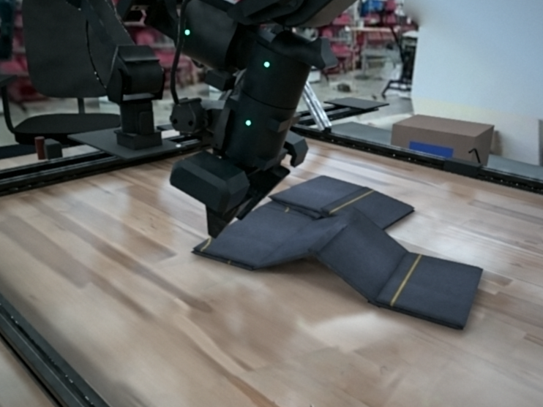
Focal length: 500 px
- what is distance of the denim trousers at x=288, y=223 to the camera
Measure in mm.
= 650
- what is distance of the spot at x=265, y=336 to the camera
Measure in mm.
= 443
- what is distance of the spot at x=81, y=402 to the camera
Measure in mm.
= 347
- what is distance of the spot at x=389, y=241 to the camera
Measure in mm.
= 589
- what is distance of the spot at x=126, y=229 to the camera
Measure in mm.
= 646
